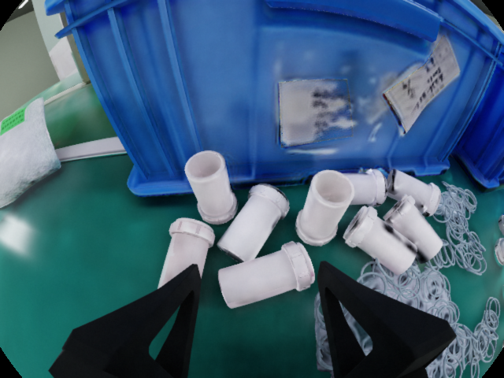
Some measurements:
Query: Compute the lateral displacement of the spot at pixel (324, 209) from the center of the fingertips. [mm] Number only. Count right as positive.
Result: +33
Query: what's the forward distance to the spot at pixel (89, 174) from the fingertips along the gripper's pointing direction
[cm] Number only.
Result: 10
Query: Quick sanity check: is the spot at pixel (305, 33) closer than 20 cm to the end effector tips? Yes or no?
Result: yes
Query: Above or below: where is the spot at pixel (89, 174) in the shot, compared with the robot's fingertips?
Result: above
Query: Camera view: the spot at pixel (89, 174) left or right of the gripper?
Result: left
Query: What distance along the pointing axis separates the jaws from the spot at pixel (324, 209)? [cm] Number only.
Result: 1
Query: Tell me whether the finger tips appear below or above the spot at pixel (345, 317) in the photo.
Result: above
